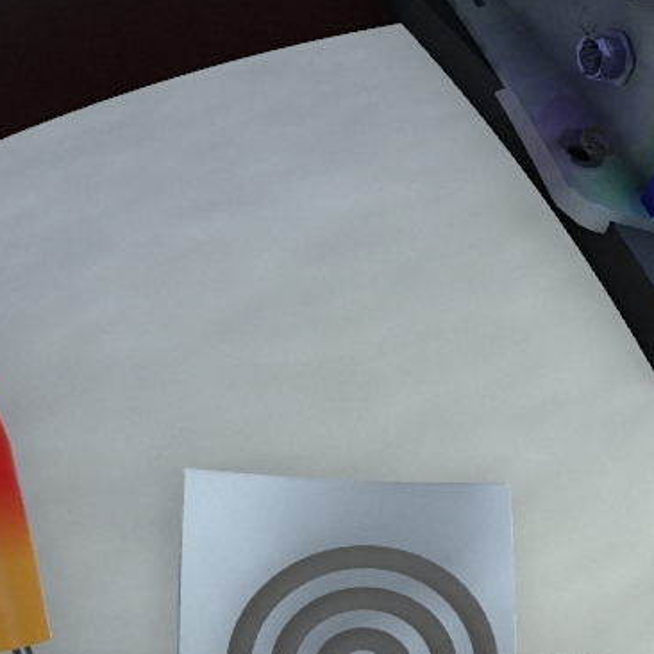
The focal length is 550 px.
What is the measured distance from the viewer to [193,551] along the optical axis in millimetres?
117

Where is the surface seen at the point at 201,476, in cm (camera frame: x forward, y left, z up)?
(12.4, 2.9, -3.5)

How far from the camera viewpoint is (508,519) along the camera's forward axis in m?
0.122

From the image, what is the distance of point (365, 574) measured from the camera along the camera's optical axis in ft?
0.381

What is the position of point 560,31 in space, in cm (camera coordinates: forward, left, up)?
(15.8, -8.1, 9.9)

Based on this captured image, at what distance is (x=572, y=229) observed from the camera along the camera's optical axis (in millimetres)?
162

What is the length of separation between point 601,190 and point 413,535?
0.351 feet

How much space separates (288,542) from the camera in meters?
0.119

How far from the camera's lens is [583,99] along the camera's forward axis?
0.518ft

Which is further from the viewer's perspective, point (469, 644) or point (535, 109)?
point (535, 109)

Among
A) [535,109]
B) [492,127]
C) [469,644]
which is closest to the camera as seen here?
[469,644]

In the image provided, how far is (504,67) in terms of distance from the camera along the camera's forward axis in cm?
16.5

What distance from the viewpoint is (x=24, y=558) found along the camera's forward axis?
0.108 meters

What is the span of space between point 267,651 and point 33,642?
0.054 metres

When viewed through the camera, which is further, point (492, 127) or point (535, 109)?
point (492, 127)
